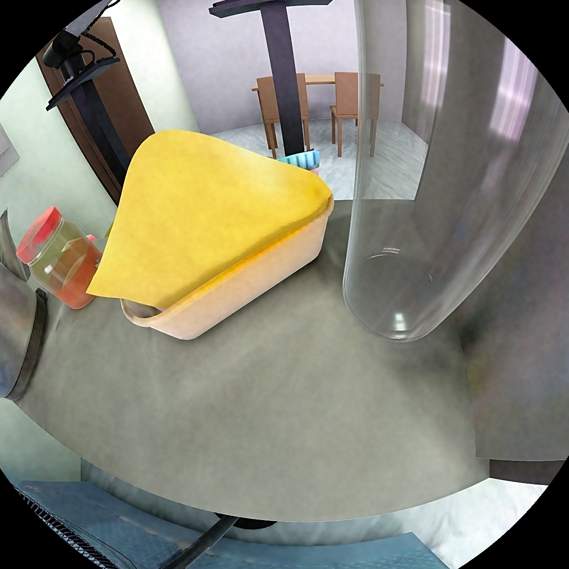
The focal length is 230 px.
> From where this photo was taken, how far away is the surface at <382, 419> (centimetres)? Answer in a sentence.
I'd say 15 cm.
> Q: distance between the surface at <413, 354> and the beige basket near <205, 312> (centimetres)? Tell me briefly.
Approximately 18 cm.
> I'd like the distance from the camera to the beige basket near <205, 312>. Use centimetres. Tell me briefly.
About 18 cm from the camera.
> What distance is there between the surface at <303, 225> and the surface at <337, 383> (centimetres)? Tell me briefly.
Roughly 13 cm.
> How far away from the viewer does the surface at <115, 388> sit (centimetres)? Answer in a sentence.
I'd say 18 cm.
